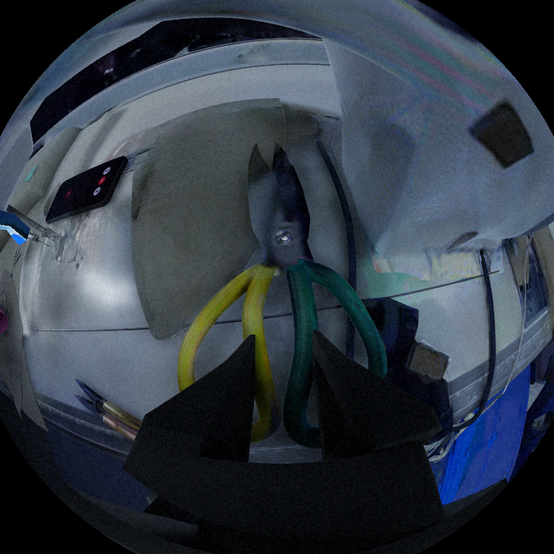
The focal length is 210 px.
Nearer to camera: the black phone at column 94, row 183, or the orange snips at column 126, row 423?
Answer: The orange snips.
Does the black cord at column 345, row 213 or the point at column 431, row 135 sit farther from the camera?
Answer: The black cord at column 345, row 213.
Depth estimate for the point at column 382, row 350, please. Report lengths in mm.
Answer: 104 mm.
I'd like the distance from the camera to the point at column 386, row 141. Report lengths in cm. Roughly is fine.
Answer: 6 cm.
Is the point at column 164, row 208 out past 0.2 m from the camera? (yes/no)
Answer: No.
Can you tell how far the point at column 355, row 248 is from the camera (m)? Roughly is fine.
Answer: 0.15 m.
